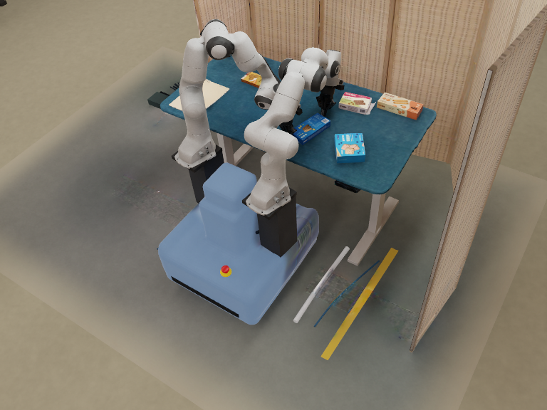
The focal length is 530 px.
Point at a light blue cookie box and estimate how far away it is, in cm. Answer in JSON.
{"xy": [346, 144], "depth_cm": 269.5}
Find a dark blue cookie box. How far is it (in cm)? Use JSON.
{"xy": [308, 133], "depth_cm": 278.6}
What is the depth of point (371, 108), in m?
2.943
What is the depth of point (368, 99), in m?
2.940
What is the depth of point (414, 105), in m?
2.877
